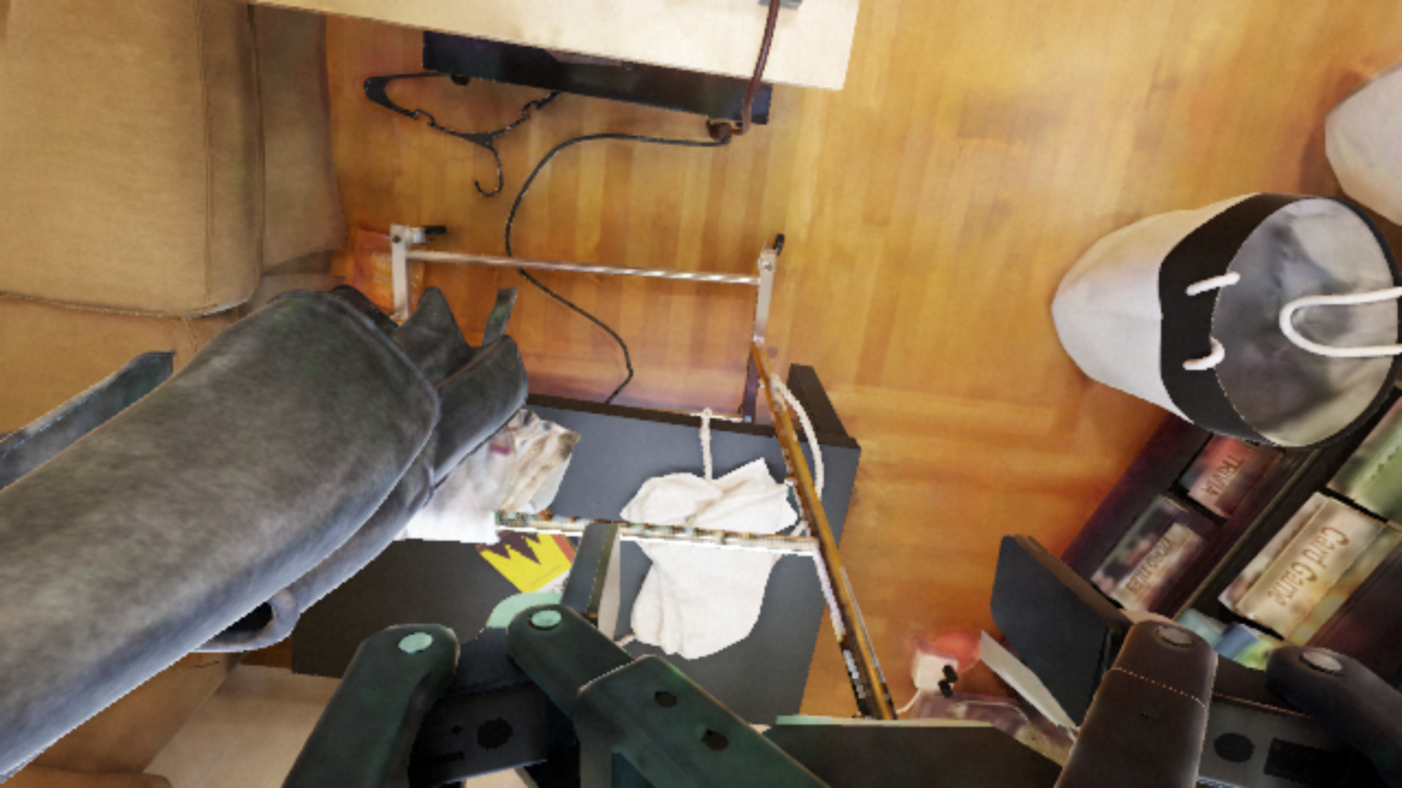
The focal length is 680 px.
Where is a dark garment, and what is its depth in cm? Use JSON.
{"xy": [156, 462], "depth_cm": 30.9}
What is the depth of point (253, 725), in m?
1.556
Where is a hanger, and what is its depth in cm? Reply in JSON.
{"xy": [371, 90], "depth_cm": 130.7}
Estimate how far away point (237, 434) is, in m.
0.349
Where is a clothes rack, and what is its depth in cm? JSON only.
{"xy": [851, 635], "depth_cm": 51.4}
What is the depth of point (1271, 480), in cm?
130.0
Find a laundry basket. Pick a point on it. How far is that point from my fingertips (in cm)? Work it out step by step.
Where the fingertips would meet: pixel (802, 539), depth ≈ 16.8 cm
Laundry basket: pixel (1276, 355), depth ≈ 128.3 cm
Forward = object depth − fingertip depth = 128.3 − 16.8 = 111.5 cm
Right of the fingertips ≈ 105.6 cm
Down from the fingertips ≈ -10.8 cm
Distance = √(forward² + right² + down²) = √(111.5² + 105.6² + (-10.8)²) = 153.9 cm
